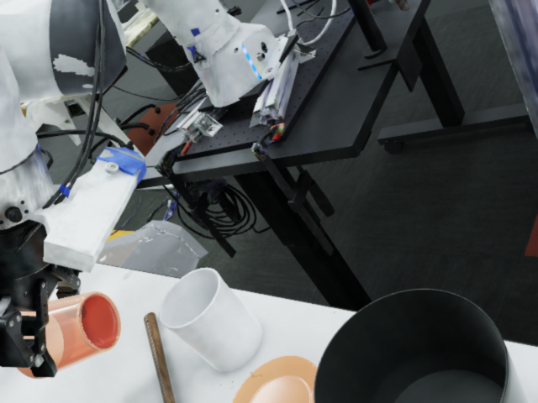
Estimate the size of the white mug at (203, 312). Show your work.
Actual span ≈ 10.6 cm
Opposite edges: (174, 283), (249, 358)
Apparent span = sqrt((249 - 174)^2 + (358 - 283)^2) = 106 px
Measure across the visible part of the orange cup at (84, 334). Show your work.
Actual span ≈ 6.2 cm
Opposite edges: (68, 297), (94, 356)
Apparent span = sqrt((94 - 68)^2 + (356 - 297)^2) = 64 px
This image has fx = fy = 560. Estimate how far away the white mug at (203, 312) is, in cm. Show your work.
Distance from the camera = focal length * actual span / apparent span = 560 * 10.6 / 106 = 56.0 cm
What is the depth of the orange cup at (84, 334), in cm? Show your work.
Distance from the camera = focal length * actual span / apparent span = 560 * 6.2 / 64 = 54.2 cm
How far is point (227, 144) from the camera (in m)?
1.089
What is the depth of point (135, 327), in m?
0.698
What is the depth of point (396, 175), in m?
2.081
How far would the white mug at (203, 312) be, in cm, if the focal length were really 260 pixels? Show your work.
Distance from the camera = focal length * actual span / apparent span = 260 * 10.6 / 106 = 26.0 cm
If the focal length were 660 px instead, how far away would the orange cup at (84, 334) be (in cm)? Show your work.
Distance from the camera = focal length * actual span / apparent span = 660 * 6.2 / 64 = 63.9 cm
